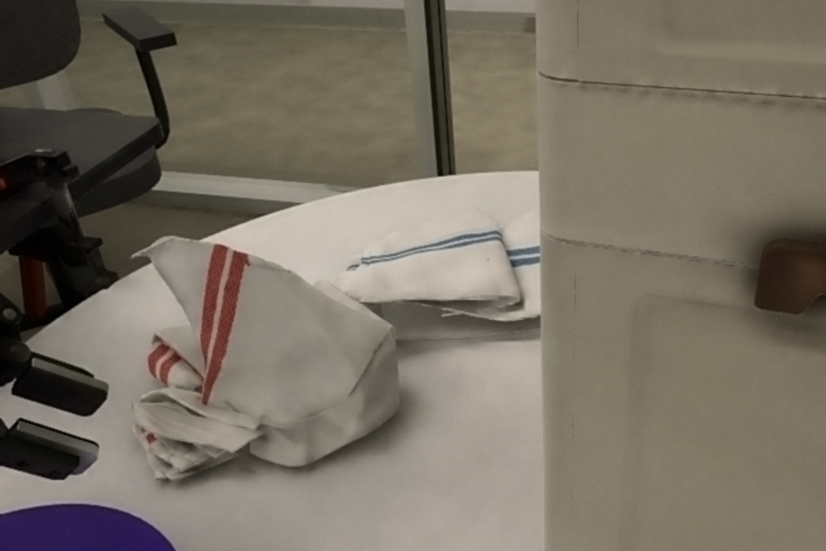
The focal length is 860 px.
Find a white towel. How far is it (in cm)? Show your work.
Position in the image: (275, 384)
Endpoints: (264, 260), (265, 460)
Size in pixels = √((265 - 264)² + (460 - 260)²) = 200 px
Real size ≈ 14.2 cm
Depth = focal length · real size / size in pixels = 860 · 14.2 / 200 = 61.1 cm
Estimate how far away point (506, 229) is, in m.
0.83
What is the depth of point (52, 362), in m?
0.39
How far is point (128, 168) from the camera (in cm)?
167.4
